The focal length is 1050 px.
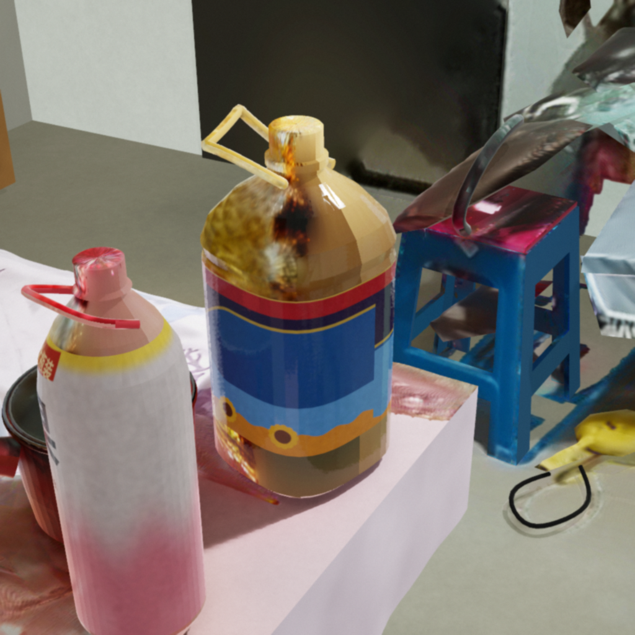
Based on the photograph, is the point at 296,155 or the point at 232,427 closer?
the point at 296,155

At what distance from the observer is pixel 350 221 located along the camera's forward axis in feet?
2.808

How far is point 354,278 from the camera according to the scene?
0.862 meters

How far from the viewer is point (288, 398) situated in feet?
2.921

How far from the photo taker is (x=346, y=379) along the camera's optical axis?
90.2 centimetres

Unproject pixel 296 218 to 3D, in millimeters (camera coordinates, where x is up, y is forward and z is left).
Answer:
(79, 838, 17)

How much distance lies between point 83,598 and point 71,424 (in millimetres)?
167

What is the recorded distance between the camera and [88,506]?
0.721 metres

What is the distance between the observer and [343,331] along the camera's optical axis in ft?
2.873

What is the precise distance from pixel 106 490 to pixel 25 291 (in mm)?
153

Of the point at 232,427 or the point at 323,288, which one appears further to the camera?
the point at 232,427

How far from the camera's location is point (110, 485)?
708 millimetres

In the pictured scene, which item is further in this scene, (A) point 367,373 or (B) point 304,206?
(A) point 367,373

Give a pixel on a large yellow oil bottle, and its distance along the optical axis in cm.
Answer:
(277, 415), 90.3 cm

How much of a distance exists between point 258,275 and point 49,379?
0.708 feet

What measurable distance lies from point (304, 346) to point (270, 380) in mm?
48

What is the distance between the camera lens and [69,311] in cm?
62.8

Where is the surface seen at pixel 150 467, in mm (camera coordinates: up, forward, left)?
(-102, 710, 114)
